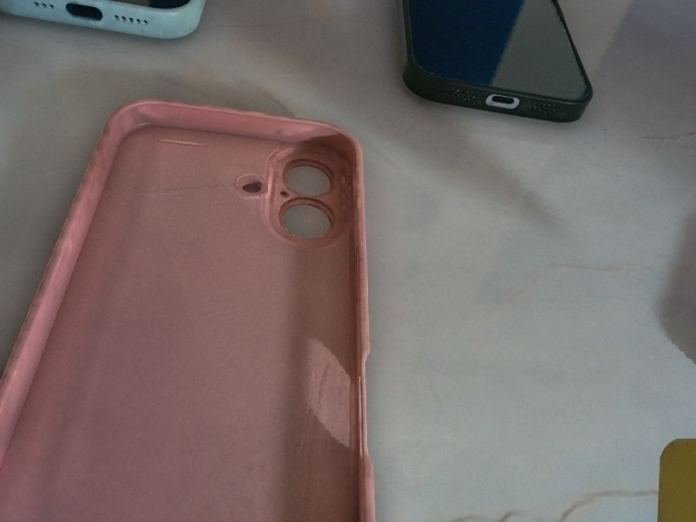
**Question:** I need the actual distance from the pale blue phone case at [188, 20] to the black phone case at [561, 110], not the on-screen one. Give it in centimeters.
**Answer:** Roughly 14.1 cm.

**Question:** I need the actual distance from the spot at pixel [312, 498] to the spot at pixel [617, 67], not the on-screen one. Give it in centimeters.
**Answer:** Roughly 23.8 cm.

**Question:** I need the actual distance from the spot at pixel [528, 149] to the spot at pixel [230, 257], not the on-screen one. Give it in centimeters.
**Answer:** Roughly 12.0 cm.

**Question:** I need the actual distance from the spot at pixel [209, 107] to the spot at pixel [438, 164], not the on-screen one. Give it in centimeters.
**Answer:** Roughly 7.6 cm.

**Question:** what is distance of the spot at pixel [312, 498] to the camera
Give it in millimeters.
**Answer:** Looks like 127 mm.

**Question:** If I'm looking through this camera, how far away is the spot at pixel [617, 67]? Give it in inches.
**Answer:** Estimated at 10.9 in.

